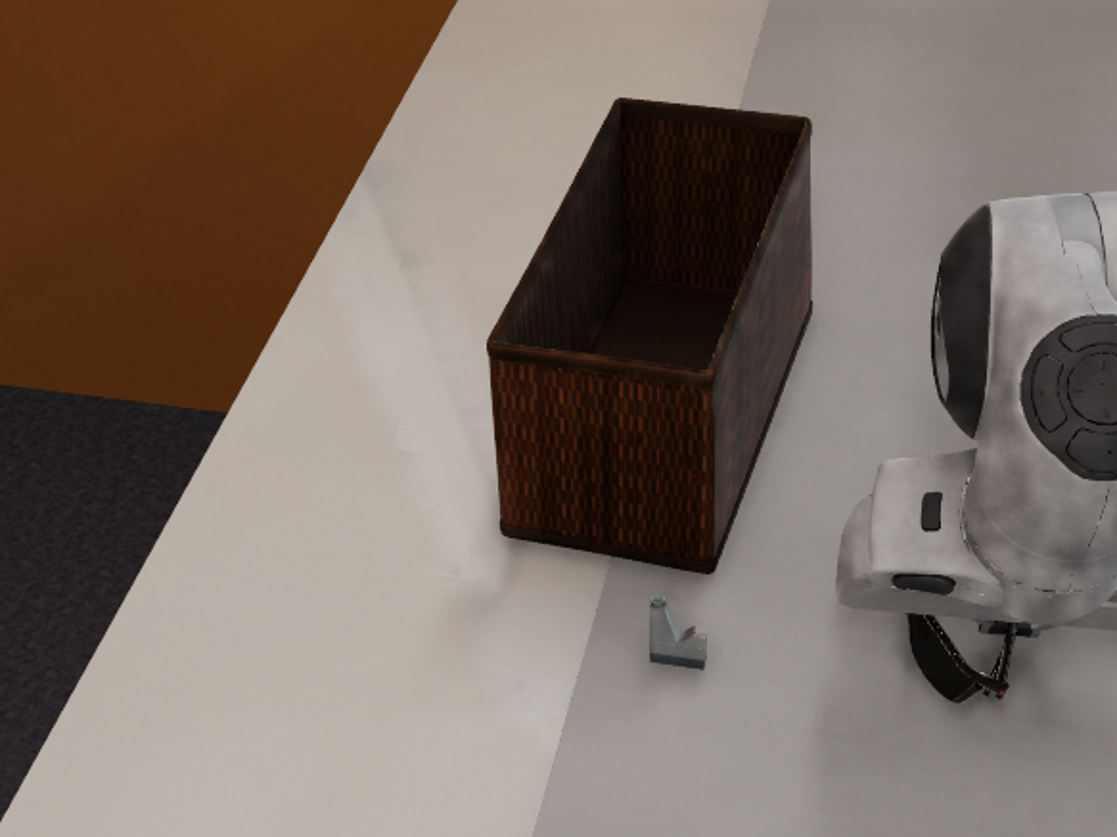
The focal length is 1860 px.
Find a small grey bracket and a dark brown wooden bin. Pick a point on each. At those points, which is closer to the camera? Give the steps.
Small grey bracket: at (684, 646), depth ~ 106.1 cm
Dark brown wooden bin: at (610, 330), depth ~ 128.1 cm
Comparison: 106.1 < 128.1
Answer: small grey bracket
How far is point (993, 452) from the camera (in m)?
0.830
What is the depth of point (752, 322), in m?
1.102
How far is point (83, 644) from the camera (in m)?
2.107
